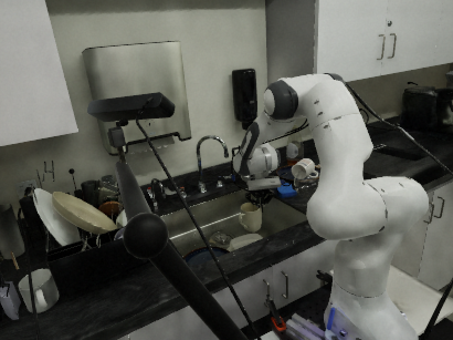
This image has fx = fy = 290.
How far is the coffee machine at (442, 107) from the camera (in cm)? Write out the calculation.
True size ≈ 31.3 cm
Endpoints: (439, 139), (444, 87)
Size in the image = √((444 − 439)² + (139 − 87)²) = 52 px
Depth = focal length × true size / size in the image = 290 × 31.3 / 52 = 174.6 cm
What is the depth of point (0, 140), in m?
0.768
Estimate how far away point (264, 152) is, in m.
1.091
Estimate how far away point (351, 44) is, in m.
1.237
